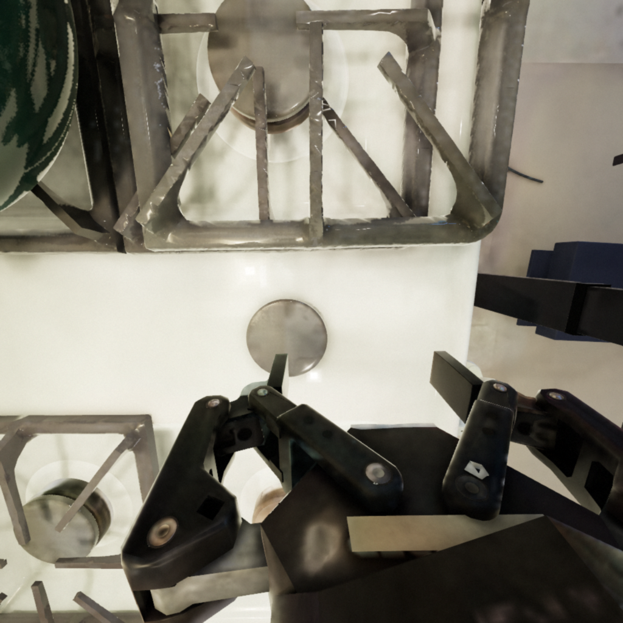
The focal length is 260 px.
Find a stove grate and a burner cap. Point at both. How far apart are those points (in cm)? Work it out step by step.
Stove grate: at (140, 29), depth ≈ 14.8 cm
Burner cap: at (267, 336), depth ≈ 21.5 cm
Gap in the image plane ≈ 18.7 cm
Depth gap = 21.5 - 14.8 = 6.7 cm
Total distance = √(gap in the image plane² + depth gap²) = √(18.7² + 6.7²) = 19.9 cm
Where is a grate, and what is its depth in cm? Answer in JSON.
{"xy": [10, 452], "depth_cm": 22.1}
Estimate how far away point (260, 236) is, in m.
0.17
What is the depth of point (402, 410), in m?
0.24
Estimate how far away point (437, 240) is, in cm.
17.0
